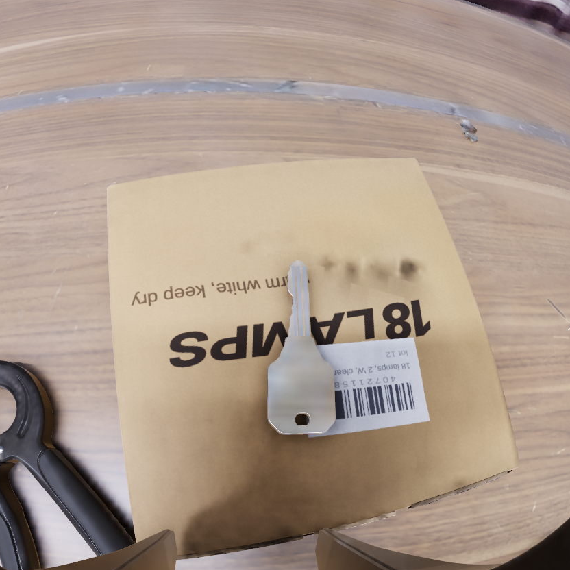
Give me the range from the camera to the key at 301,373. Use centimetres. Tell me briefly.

I'd say 14.7 centimeters.

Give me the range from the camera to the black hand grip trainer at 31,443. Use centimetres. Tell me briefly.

I'd say 17.9 centimeters.

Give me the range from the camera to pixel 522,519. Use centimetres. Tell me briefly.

I'd say 22.1 centimeters.

